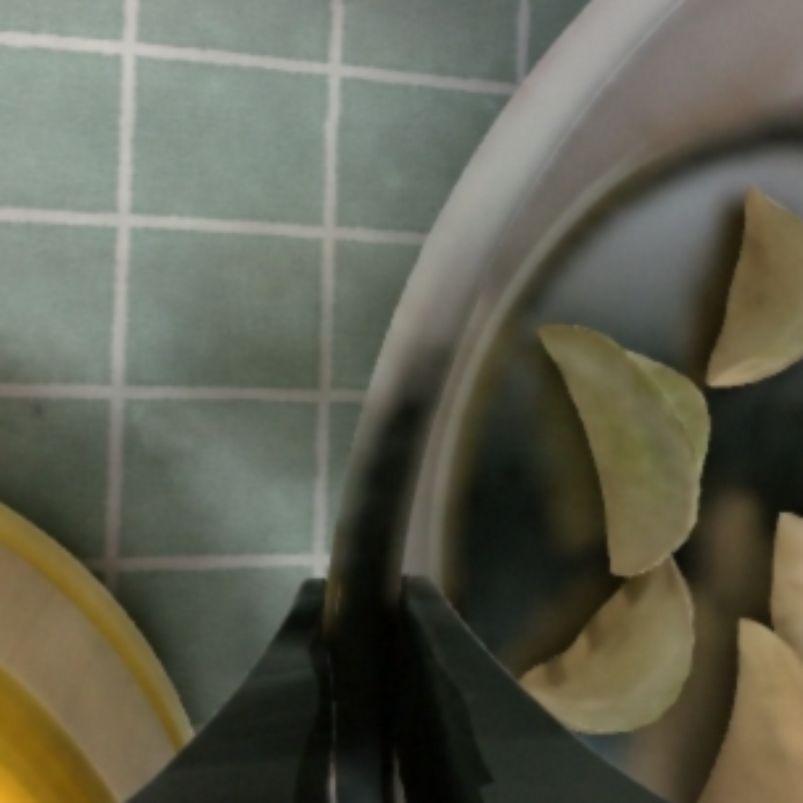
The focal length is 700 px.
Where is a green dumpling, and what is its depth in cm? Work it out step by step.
Location: (632, 450)
Edge pixels: (613, 341), (676, 549)
Span in pixels = sqrt((676 - 613)^2 + (549 - 341)^2) = 217 px
Real span: about 4.5 cm
Depth = focal length * real span / span in pixels = 700 * 4.5 / 217 = 14.5 cm
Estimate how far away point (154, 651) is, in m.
0.162
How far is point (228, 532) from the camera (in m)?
0.165
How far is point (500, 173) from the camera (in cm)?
9.3
